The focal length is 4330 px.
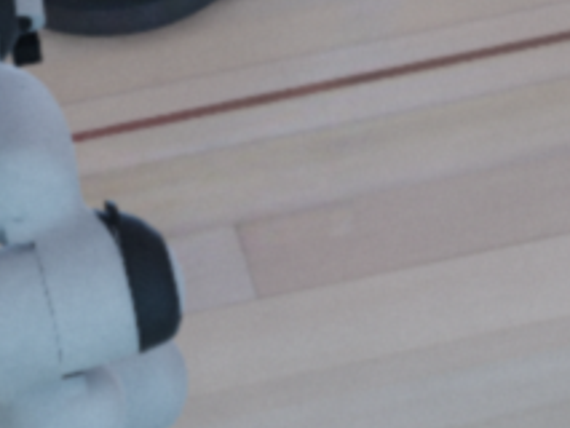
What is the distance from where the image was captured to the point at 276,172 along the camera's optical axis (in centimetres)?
432.4

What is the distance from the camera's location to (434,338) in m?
4.172

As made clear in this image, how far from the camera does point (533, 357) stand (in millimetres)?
4151

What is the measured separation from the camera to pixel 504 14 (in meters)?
4.453

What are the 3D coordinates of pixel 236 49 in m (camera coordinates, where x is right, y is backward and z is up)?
(-0.049, -4.438, 0.169)

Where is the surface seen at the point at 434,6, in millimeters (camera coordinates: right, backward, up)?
(155, -4465, 214)

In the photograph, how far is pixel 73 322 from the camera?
10.979 feet

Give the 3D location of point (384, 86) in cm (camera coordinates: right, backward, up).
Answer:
(10.1, -439.4, 12.9)

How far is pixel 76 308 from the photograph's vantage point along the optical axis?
3345mm

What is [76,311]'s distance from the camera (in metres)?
3.345

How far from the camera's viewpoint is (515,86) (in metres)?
4.385

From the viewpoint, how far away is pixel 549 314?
164.76 inches
